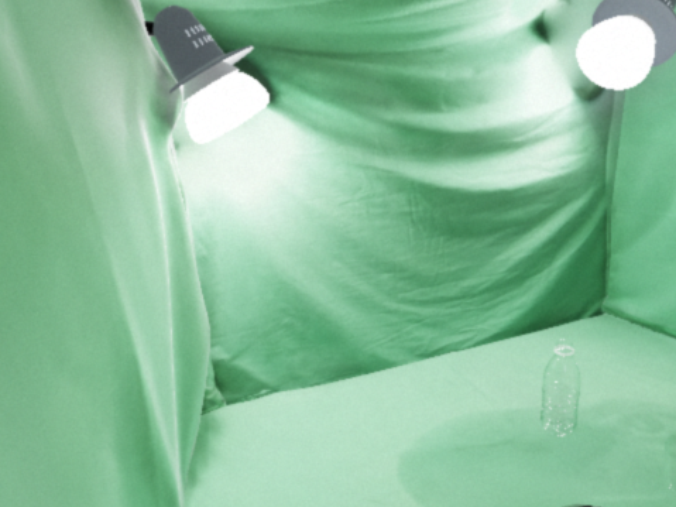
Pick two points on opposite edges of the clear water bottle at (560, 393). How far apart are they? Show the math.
Physical size ≈ 17.7 cm
Edges: (558, 436), (564, 338)
Size in the image = sqrt((564 - 558)^2 + (436 - 338)^2) = 98 px
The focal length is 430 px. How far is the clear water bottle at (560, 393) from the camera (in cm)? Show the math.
Distance from the camera = focal length * physical size / size in the image = 430 * 17.7 / 98 = 77.7 cm
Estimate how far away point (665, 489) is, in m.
0.64
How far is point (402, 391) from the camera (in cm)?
95.0
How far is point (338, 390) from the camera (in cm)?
98.1
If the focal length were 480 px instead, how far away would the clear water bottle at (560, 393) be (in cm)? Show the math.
Distance from the camera = focal length * physical size / size in the image = 480 * 17.7 / 98 = 86.7 cm
